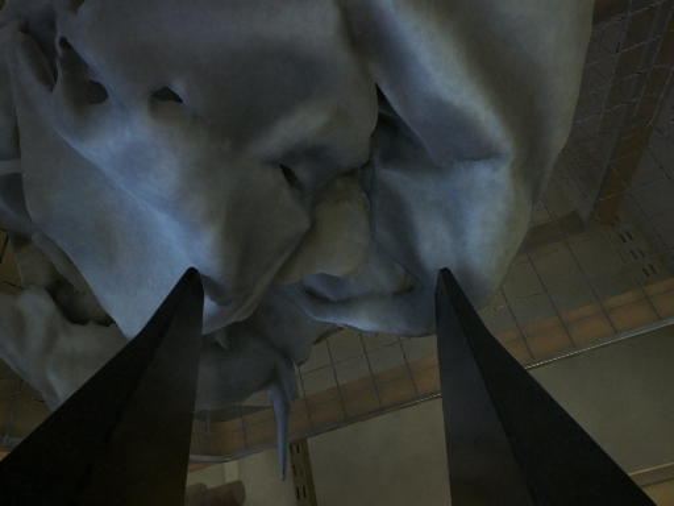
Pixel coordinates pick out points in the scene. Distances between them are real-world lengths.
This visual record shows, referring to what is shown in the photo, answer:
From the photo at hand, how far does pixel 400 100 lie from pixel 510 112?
2.8 centimetres

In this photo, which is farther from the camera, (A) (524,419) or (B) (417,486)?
(B) (417,486)

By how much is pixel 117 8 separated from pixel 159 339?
7.3 centimetres

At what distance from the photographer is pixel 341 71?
0.359ft

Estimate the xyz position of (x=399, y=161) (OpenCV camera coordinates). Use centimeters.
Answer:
(2.1, -3.1, 14.5)

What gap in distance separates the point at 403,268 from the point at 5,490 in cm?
13.2

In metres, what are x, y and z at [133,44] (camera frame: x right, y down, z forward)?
(-0.040, -0.041, 0.085)

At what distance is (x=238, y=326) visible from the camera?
0.273m

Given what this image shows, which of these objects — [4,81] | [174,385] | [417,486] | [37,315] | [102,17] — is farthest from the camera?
[417,486]

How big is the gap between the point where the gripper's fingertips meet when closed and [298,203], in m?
0.026

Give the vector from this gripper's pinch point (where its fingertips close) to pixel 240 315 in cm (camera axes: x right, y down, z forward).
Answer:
(-3.2, 1.5, 3.1)

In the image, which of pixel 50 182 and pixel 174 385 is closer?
pixel 174 385

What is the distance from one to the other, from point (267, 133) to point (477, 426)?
0.289 feet

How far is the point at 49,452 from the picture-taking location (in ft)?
0.276

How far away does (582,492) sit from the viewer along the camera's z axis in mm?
78

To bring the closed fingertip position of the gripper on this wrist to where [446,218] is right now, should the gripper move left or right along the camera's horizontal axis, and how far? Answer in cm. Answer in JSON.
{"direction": "right", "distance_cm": 4.0}

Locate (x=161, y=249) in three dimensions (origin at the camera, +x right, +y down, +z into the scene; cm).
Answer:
(-6.2, -0.1, 15.2)

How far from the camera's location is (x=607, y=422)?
2.033 feet

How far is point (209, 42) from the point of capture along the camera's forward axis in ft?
0.294

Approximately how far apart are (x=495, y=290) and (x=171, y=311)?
96mm

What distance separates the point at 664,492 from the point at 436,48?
234 mm

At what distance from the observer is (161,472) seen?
0.111m

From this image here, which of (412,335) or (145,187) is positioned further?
(412,335)

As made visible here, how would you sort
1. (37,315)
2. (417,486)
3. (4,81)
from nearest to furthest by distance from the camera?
(4,81), (37,315), (417,486)

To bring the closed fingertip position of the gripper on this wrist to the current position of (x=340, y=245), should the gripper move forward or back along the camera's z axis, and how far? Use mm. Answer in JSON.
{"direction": "forward", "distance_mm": 50}

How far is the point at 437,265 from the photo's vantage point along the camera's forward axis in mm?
145

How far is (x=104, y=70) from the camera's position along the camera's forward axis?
8.7 cm
